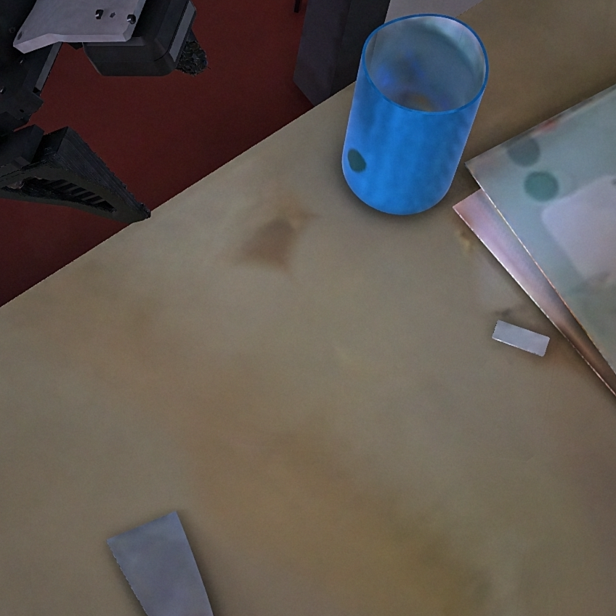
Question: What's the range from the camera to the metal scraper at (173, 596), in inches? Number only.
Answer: 34.2

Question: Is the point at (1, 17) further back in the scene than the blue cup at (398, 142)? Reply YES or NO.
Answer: NO

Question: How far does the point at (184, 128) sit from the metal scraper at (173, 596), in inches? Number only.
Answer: 22.1

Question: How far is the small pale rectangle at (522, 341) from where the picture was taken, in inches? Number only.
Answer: 37.6

